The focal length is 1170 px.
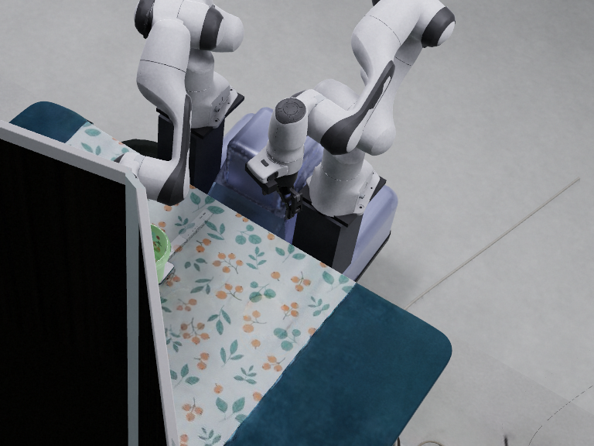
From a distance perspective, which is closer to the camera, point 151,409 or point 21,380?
point 151,409

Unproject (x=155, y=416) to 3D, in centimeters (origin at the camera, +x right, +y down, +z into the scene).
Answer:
(-24.1, 32.8, 198.7)

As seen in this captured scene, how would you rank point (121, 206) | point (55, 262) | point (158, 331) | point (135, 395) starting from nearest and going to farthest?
1. point (158, 331)
2. point (121, 206)
3. point (55, 262)
4. point (135, 395)

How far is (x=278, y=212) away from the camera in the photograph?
3418mm

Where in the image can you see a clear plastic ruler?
(178,244)

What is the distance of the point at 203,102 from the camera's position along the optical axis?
331.9 centimetres

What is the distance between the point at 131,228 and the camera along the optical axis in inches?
80.60

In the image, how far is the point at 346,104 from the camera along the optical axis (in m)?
2.975

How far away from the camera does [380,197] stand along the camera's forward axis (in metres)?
3.745

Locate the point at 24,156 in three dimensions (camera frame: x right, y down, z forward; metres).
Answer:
(-0.473, -0.116, 2.035)

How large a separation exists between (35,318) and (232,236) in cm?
81.8

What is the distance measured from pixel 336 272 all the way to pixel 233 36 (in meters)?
0.685

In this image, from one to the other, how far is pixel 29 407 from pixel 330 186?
0.981 m

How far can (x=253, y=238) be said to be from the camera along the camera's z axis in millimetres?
3174

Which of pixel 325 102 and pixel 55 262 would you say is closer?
pixel 55 262

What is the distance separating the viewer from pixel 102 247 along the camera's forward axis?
2.163 m

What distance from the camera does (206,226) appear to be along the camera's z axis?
10.439ft

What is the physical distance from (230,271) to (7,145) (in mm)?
1149
